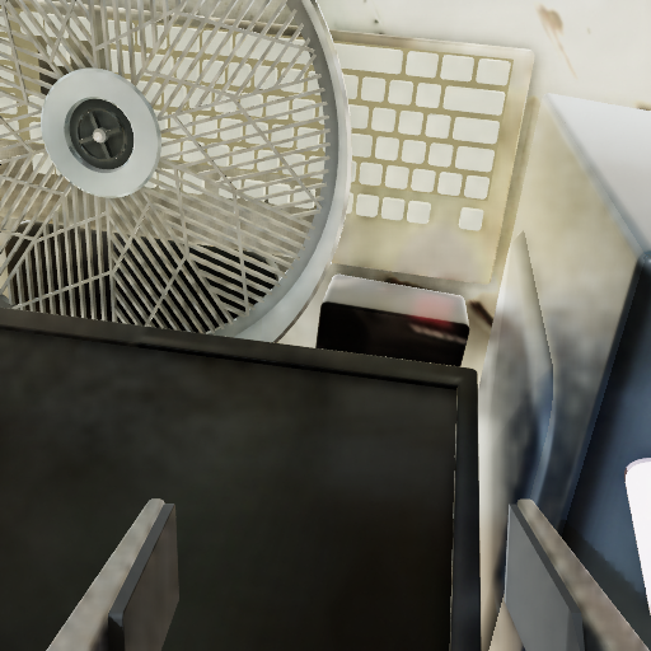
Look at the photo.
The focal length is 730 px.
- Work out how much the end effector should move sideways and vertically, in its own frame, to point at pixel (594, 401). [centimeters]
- 7.5 centimeters to the right; 3.5 centimeters up.
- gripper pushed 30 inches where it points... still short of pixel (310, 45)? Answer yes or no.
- No.
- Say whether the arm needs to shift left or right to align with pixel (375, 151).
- Right.
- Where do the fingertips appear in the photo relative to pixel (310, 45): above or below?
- Below.
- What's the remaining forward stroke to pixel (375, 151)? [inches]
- 13.3 inches.
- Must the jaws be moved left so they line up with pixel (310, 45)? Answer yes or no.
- Yes.
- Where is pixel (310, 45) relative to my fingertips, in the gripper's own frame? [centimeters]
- 1.4 centimeters to the left; 18.6 centimeters up; 31.6 centimeters forward.
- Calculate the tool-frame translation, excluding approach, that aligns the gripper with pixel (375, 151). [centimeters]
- 3.1 centimeters to the right; 12.0 centimeters up.
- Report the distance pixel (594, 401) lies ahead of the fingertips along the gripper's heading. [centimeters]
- 2.4 centimeters.
